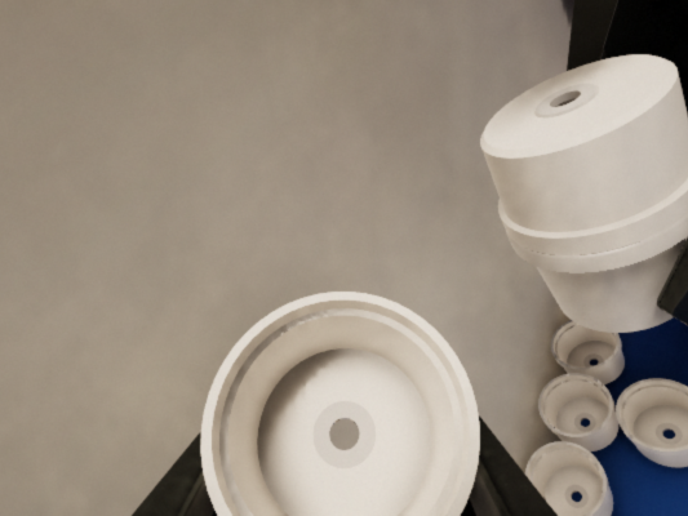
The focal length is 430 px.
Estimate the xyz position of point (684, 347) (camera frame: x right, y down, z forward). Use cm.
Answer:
(25.8, 6.8, 31.1)

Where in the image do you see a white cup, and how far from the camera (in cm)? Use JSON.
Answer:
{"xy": [292, 459], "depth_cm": 9.9}

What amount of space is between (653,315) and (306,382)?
0.316 ft

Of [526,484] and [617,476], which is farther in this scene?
[617,476]

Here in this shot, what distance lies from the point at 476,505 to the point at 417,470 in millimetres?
23

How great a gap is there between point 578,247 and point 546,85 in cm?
4.8

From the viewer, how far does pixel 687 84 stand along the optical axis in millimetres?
136

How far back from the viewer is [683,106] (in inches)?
3.56

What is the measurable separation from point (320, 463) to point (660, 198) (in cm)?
9.8

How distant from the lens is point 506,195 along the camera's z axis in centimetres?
11.1

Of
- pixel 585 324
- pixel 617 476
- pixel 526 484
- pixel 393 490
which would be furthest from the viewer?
pixel 617 476

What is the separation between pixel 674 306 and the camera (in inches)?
3.97

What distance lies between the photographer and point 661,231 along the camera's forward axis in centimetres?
9.5

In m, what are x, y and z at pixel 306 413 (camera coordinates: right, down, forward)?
(-0.009, 0.038, 0.104)

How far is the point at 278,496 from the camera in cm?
9.5

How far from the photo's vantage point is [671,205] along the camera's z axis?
9.2 centimetres

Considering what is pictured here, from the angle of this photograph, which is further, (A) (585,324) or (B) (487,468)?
(A) (585,324)

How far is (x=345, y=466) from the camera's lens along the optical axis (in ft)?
0.32
